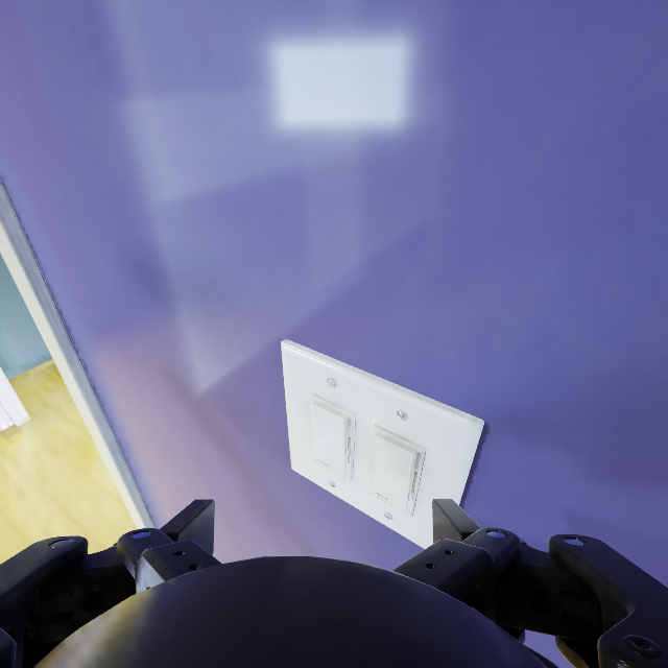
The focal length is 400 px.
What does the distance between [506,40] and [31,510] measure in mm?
2009

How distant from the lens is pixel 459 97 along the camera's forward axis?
0.137 m

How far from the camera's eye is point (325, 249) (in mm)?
201

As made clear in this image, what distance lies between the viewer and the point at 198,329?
0.308 metres

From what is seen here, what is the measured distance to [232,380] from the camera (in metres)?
0.316

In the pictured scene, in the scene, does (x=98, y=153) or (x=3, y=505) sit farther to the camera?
(x=3, y=505)

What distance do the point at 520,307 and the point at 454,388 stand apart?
0.055 meters

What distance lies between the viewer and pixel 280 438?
1.037 feet

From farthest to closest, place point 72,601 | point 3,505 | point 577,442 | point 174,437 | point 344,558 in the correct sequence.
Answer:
point 3,505
point 174,437
point 344,558
point 577,442
point 72,601

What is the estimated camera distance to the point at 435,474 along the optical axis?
0.735 feet

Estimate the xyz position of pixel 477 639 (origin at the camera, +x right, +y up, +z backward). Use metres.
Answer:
(0.012, -0.026, -0.034)

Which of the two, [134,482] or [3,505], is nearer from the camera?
[134,482]

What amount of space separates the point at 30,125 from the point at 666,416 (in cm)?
43.9

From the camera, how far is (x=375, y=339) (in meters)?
0.210

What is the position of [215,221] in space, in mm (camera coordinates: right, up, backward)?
(-71, 68, -238)

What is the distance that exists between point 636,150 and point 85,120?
30.9 cm

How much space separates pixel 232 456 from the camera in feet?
1.261
